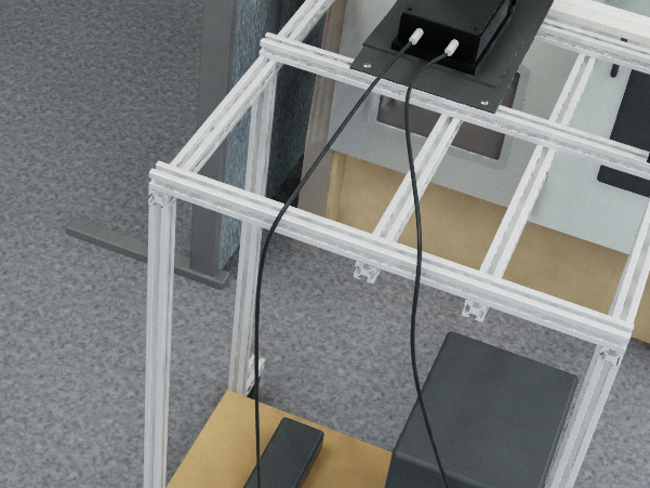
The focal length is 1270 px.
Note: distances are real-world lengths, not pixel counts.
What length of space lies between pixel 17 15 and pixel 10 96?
27.1cm

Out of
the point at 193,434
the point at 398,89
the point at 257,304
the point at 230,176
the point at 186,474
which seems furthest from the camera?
the point at 230,176

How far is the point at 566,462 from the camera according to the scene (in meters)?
1.209

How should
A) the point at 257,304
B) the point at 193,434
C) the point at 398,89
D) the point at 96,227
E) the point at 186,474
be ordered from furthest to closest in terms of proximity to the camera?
1. the point at 96,227
2. the point at 193,434
3. the point at 186,474
4. the point at 398,89
5. the point at 257,304

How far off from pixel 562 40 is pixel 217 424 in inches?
26.26

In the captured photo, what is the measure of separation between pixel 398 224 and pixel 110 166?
1092 mm

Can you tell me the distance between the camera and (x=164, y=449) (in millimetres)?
1465

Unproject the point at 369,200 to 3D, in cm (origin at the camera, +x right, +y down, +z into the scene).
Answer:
(7.1, -7.0, 204.8)

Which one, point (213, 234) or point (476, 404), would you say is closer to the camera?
point (476, 404)

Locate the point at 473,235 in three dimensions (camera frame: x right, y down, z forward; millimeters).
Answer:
(234, -14, 2011)

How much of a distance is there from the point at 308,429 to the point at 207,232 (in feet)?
1.367

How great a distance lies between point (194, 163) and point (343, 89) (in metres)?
0.664

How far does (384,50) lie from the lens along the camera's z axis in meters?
1.369

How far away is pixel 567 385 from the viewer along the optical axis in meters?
1.442

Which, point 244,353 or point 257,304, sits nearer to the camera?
point 257,304

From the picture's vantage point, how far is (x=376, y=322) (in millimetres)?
1978

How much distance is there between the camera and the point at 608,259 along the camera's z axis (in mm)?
1940

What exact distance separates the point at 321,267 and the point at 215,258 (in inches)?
7.46

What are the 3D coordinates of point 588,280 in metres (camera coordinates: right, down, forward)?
(0.411, 0.057, 1.979)

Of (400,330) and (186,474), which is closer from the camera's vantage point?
(186,474)

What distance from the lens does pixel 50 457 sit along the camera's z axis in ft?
5.649

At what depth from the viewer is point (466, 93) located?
4.361 feet

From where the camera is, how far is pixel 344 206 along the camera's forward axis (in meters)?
2.075
